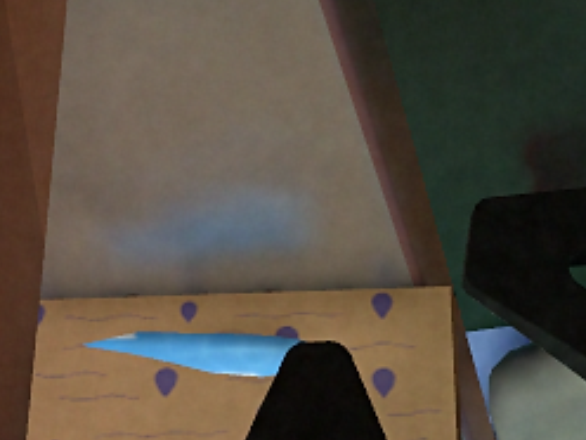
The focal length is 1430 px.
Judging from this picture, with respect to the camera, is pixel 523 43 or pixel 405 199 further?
pixel 523 43

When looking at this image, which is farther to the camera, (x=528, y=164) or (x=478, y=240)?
(x=528, y=164)

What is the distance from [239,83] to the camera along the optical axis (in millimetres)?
310

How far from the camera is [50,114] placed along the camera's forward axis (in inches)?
6.33

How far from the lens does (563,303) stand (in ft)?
0.654

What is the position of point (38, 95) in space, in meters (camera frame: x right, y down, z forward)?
(-0.026, -0.013, 0.148)

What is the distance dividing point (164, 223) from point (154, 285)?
3.7 cm

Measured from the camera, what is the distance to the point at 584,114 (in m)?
1.638

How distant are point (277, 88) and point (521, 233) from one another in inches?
4.63

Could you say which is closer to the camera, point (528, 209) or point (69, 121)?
point (528, 209)

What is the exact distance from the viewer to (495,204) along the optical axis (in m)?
0.206

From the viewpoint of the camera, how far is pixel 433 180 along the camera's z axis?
177.5 centimetres

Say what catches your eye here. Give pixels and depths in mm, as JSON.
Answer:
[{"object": "blue wipe pack", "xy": [187, 353], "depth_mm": 391}]

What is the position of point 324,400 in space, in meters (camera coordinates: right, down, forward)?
(0.002, 0.014, 0.107)

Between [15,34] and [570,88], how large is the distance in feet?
4.947

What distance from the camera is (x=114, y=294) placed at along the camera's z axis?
404mm

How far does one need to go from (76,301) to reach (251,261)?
0.179 feet

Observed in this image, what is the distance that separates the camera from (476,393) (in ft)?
1.784
